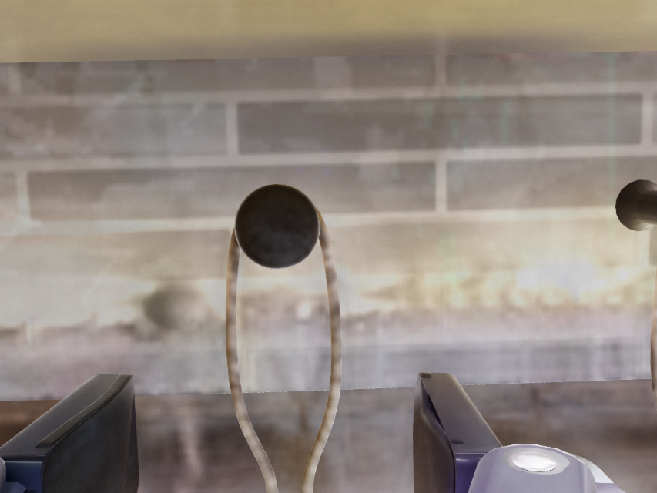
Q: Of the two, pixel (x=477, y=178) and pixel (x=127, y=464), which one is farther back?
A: pixel (x=477, y=178)
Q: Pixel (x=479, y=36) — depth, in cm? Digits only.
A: 15.2
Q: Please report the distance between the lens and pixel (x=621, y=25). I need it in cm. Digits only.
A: 14.3
